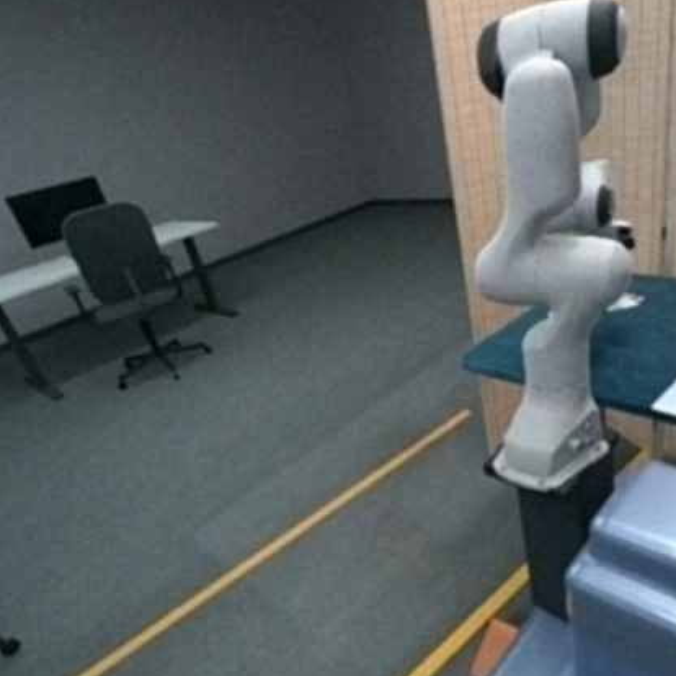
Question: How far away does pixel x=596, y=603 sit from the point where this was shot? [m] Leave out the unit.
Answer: 0.755

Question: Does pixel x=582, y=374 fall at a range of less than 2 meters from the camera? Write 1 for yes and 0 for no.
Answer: 1

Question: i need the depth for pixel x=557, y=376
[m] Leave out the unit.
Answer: 0.887

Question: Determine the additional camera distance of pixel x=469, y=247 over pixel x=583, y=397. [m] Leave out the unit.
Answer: 0.994

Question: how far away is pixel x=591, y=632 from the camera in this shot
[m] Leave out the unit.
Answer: 0.792

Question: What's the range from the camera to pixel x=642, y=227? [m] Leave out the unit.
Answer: 1.671

